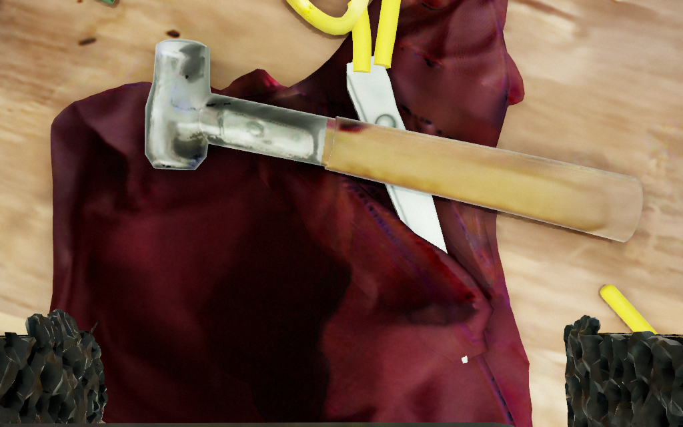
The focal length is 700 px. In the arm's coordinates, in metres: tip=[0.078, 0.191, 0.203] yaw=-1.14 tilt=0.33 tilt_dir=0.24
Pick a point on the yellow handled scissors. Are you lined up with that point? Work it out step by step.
Yellow handled scissors: at (376, 106)
Spot straight below the gripper: (307, 311)
Offset right in the picture ≈ 0.033 m
Offset up in the picture ≈ 0.099 m
Picture right, in the arm's axes = (cos(yaw), sin(yaw)) = (cos(-1.14), sin(-1.14)) = (0.418, -0.909)
Picture up, in the arm's axes = (-sin(yaw), cos(yaw)) = (0.909, 0.418)
Move = offset right × picture right + offset up × picture up = 0.033 × (0.418, -0.909) + 0.099 × (0.909, 0.418) = (0.104, 0.011) m
Target = tip + move = (0.078, 0.191) + (0.104, 0.011) = (0.182, 0.202) m
Distance to move = √(0.104² + 0.011²) = 0.105 m
Lined up (within 0.02 m)? 0.105 ≥ 0.02, so no
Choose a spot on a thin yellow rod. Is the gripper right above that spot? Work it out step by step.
Thin yellow rod: at (625, 307)
Spot straight below the gripper: (307, 311)
Offset right in the picture ≈ 0.156 m
Offset up in the picture ≈ 0.001 m
Picture right, in the arm's axes = (cos(yaw), sin(yaw)) = (cos(-1.14), sin(-1.14)) = (0.418, -0.909)
Picture up, in the arm's axes = (-sin(yaw), cos(yaw)) = (0.909, 0.418)
Move = offset right × picture right + offset up × picture up = 0.156 × (0.418, -0.909) + 0.001 × (0.909, 0.418) = (0.066, -0.141) m
Target = tip + move = (0.078, 0.191) + (0.066, -0.141) = (0.144, 0.050) m
Distance to move = √(0.066² + (-0.141)²) = 0.156 m
Lined up (within 0.02 m)? 0.156 ≥ 0.02, so no
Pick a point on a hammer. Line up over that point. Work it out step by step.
Hammer: at (169, 142)
Spot straight below the gripper: (307, 311)
Offset right in the picture ≈ -0.061 m
Offset up in the picture ≈ 0.074 m
Picture right, in the arm's axes = (cos(yaw), sin(yaw)) = (cos(-1.14), sin(-1.14)) = (0.418, -0.909)
Picture up, in the arm's axes = (-sin(yaw), cos(yaw)) = (0.909, 0.418)
Move = offset right × picture right + offset up × picture up = -0.061 × (0.418, -0.909) + 0.074 × (0.909, 0.418) = (0.042, 0.086) m
Target = tip + move = (0.078, 0.191) + (0.042, 0.086) = (0.120, 0.277) m
Distance to move = √(0.042² + 0.086²) = 0.096 m
Lined up before the move (within 0.02 m)? 0.096 ≥ 0.02, so no
